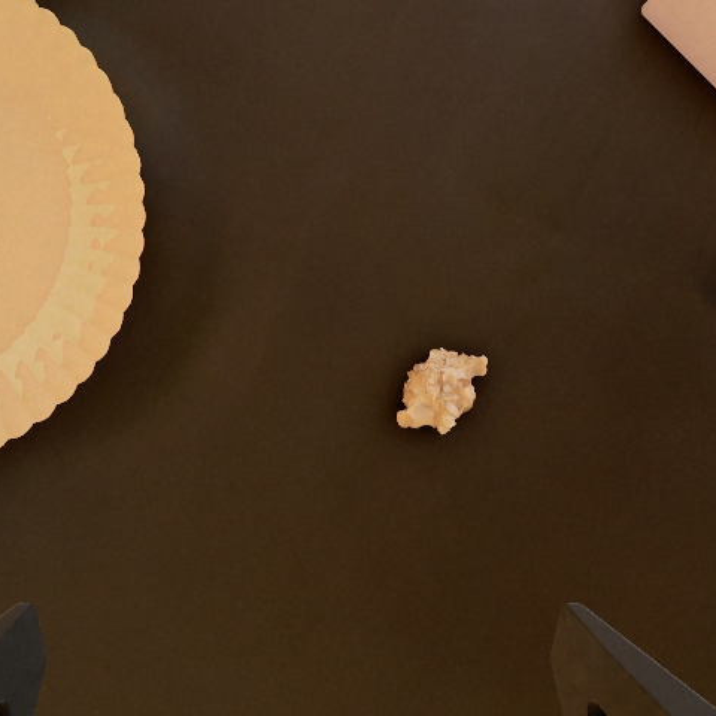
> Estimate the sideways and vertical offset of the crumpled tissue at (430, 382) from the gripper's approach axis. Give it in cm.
Move 4.9 cm right and 2.7 cm down.
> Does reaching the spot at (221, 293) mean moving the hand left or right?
Left, I think.
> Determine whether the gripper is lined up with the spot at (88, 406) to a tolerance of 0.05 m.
Nope
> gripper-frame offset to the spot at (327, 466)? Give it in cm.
It's 1.1 cm right, 6.8 cm down and 14.5 cm forward.
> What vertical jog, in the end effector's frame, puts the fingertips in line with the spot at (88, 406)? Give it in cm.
Shift 4.6 cm down.
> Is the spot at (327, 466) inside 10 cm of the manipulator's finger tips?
Nope
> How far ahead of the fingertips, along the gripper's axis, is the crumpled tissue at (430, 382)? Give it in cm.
Still 14.1 cm.
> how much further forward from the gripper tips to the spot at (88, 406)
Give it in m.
The spot at (88, 406): 0.156 m.
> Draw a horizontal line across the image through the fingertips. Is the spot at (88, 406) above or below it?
The spot at (88, 406) appears above the fingertips in the image.
